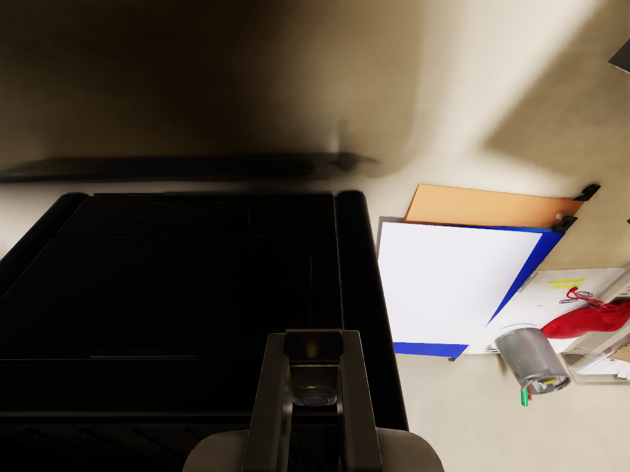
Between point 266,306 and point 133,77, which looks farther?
point 133,77

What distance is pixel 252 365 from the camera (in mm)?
220

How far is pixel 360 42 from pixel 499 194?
0.795 ft

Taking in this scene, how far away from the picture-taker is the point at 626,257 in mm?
459

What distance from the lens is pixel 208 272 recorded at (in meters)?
0.28

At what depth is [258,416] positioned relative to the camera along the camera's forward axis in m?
0.07

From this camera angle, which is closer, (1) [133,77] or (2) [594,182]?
(1) [133,77]

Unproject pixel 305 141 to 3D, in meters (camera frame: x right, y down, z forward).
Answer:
(-0.010, -0.100, 0.327)

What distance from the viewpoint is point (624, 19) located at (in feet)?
0.82

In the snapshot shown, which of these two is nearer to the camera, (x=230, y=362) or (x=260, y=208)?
(x=230, y=362)

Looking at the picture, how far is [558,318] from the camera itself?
1.881 ft

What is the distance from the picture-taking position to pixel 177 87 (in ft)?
0.95

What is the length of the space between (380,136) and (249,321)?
0.22 metres

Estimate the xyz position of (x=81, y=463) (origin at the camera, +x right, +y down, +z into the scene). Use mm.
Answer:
(-265, 258, 352)

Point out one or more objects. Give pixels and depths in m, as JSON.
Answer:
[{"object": "blue folder", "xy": [529, 266], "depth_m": 0.437}, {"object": "red drawstring pouch", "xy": [607, 317], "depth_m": 0.511}, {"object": "grey pen holder", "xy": [522, 354], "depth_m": 0.582}]

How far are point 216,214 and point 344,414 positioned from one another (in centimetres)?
28.0

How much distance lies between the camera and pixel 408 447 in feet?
0.21

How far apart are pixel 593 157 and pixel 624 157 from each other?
1.33 inches
